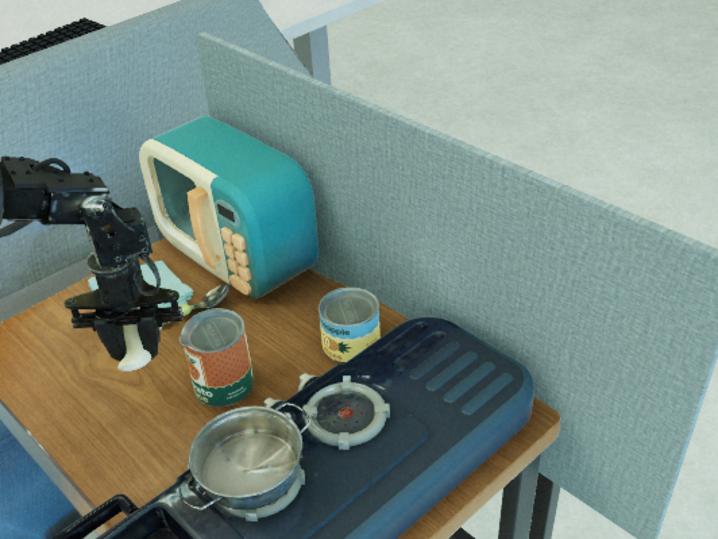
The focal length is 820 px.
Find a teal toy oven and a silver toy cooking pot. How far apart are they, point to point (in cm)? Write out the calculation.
Teal toy oven: pixel (227, 180), depth ≈ 92.5 cm
Silver toy cooking pot: pixel (261, 472), depth ≈ 73.2 cm
Offset across the image ≈ 30.0 cm
Depth offset = 92.5 − 73.2 = 19.3 cm
Total distance = √(offset across the image² + depth offset²) = √(30.0² + 19.3²) = 35.7 cm
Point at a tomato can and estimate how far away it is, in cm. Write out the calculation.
Location: (209, 351)
Edges: (205, 310), (233, 405)
Size in pixels = √((233 − 205)² + (405 − 310)²) = 99 px
Real size ≈ 10.5 cm
Depth = focal length × real size ÷ size in pixels = 820 × 10.5 ÷ 99 = 87.0 cm
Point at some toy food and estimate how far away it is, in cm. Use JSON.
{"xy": [130, 364], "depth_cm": 75.0}
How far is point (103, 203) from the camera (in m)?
0.65
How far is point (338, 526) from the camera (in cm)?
70.3
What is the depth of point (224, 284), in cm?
103.6
